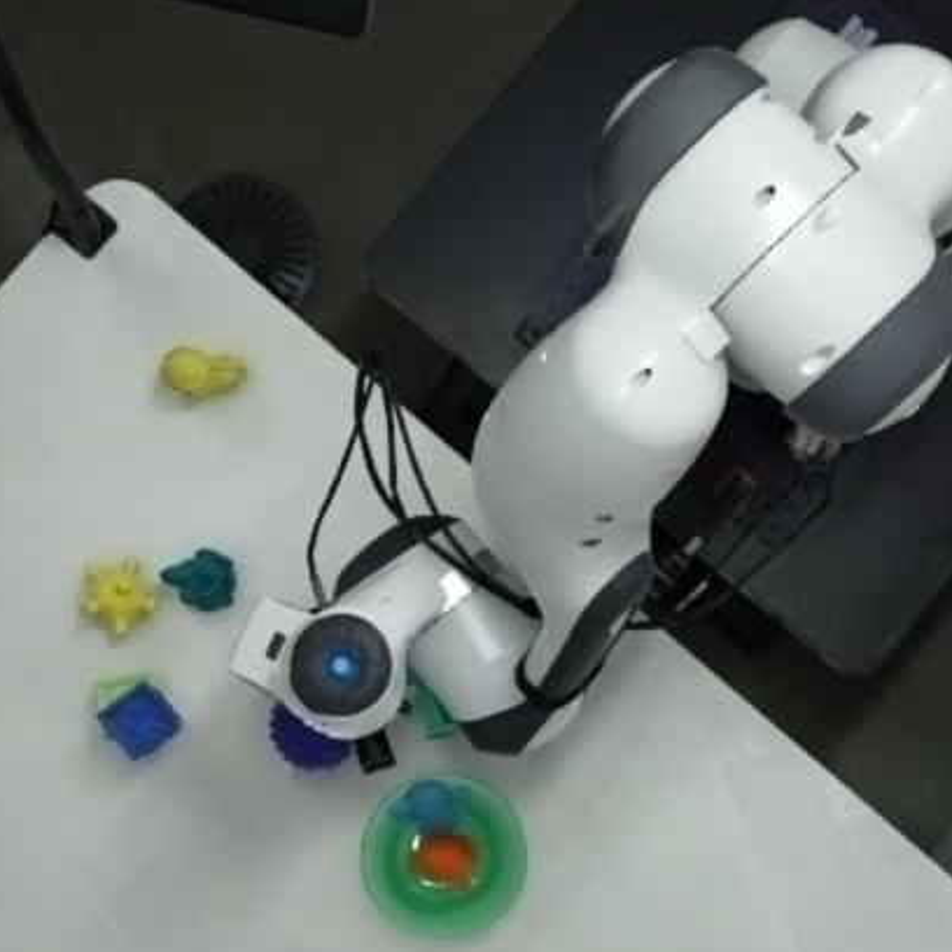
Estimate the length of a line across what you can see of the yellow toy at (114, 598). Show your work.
Actual size ≈ 7.1 cm
Endpoints: (99, 565), (130, 630)
Apparent size = √((130 - 99)² + (630 - 565)²) = 72 px
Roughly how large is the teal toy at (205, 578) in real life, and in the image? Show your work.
Actual size ≈ 5.9 cm
Endpoints: (183, 601), (227, 557)
Apparent size = √((227 - 183)² + (601 - 557)²) = 62 px
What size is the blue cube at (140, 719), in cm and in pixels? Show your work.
Actual size ≈ 5.6 cm
Endpoints: (122, 695), (160, 746)
Apparent size = √((160 - 122)² + (746 - 695)²) = 64 px
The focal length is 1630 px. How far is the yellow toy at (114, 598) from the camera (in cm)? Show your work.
Depth = focal length × actual size / apparent size = 1630 × 7.1 / 72 = 160.7 cm
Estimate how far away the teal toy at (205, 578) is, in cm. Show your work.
Depth = focal length × actual size / apparent size = 1630 × 5.9 / 62 = 155.1 cm
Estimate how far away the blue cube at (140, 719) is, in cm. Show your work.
Depth = focal length × actual size / apparent size = 1630 × 5.6 / 64 = 142.6 cm
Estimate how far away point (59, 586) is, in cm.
155.3
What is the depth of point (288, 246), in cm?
218.9
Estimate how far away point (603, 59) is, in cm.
149.9
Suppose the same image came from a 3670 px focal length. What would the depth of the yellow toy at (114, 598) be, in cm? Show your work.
Depth = focal length × actual size / apparent size = 3670 × 7.1 / 72 = 361.9 cm
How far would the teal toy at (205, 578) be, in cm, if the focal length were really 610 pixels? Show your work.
Depth = focal length × actual size / apparent size = 610 × 5.9 / 62 = 58.0 cm
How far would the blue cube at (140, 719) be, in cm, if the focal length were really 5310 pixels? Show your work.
Depth = focal length × actual size / apparent size = 5310 × 5.6 / 64 = 464.6 cm
